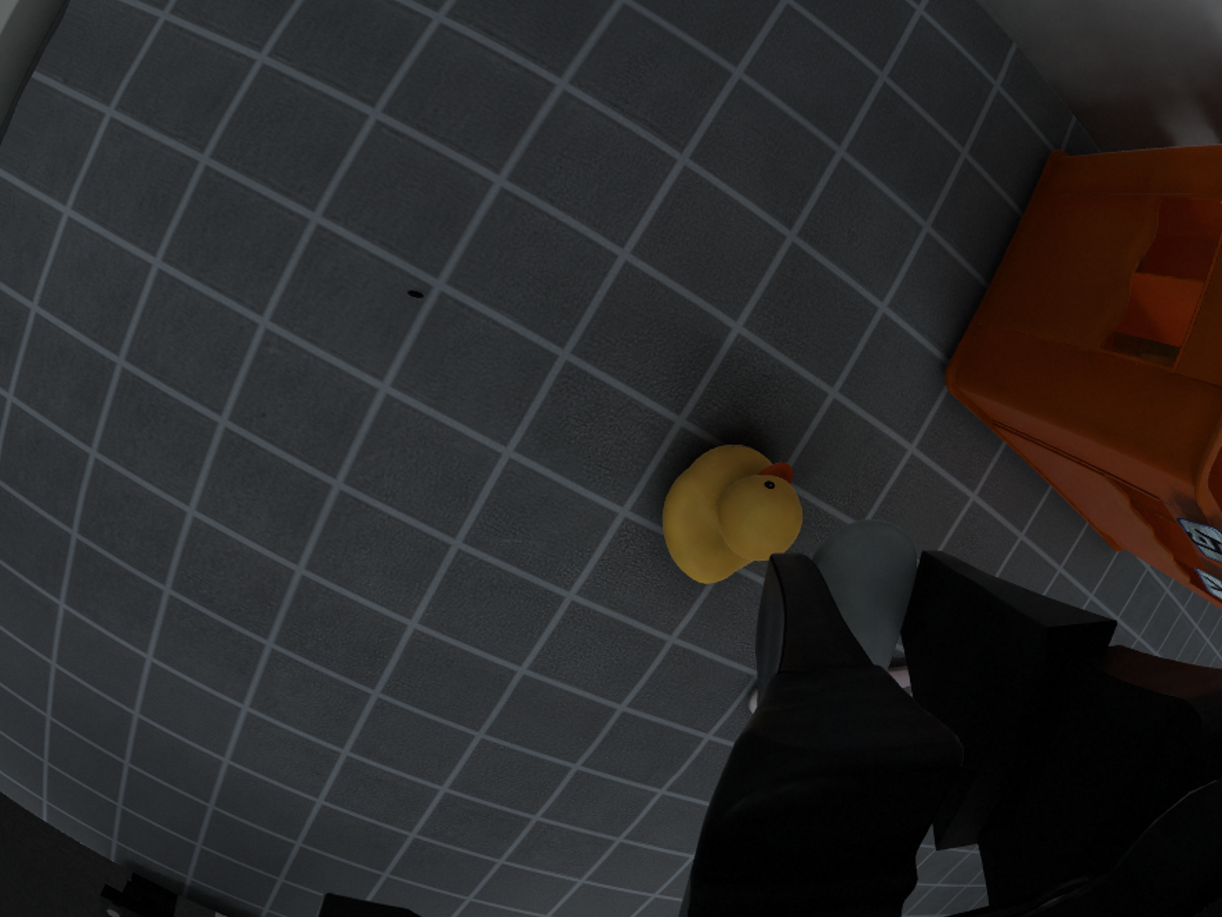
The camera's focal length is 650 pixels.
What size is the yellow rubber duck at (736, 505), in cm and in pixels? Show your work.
Physical size ~ 4.8 cm
Edge pixels: (664, 537), (792, 481)
Size in the image = sqrt((792 - 664)**2 + (537 - 481)**2) = 140 px
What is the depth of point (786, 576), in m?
0.100
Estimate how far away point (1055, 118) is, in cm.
22.0
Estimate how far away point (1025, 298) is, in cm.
21.1
